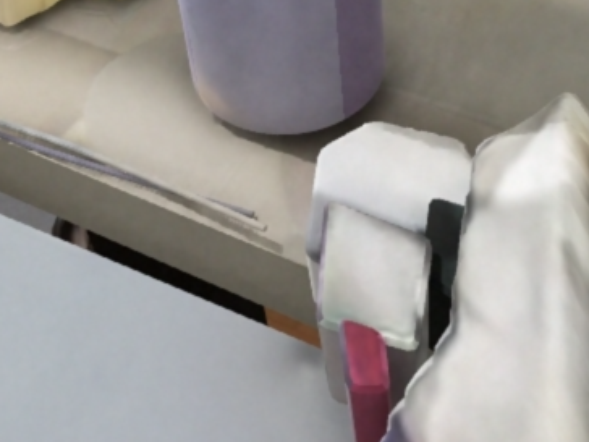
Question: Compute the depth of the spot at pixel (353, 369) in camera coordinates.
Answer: 253 mm

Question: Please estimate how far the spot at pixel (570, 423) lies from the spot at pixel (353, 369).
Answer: 54 mm

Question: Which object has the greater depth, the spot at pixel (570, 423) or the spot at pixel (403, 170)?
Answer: the spot at pixel (403, 170)

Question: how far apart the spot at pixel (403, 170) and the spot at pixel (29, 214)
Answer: 1068 mm

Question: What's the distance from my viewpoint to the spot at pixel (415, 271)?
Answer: 271 mm

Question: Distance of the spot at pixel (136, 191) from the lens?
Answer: 358 mm

